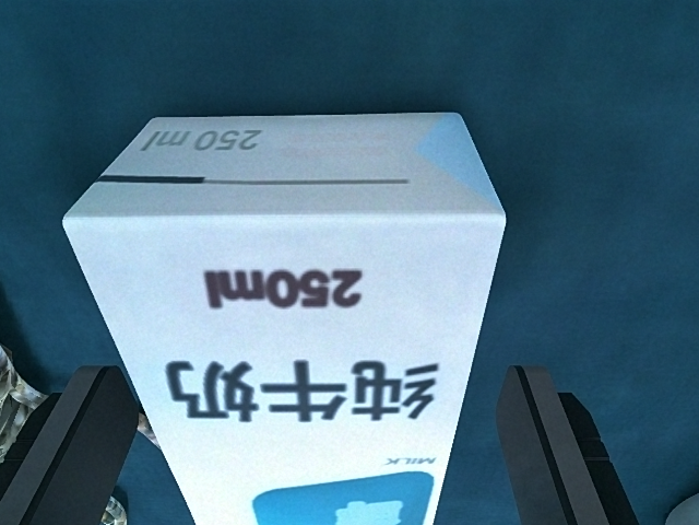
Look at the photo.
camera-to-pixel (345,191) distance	0.073 m.
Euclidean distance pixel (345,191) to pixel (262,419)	0.051 m.
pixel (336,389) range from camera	0.090 m.
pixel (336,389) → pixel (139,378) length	0.037 m.
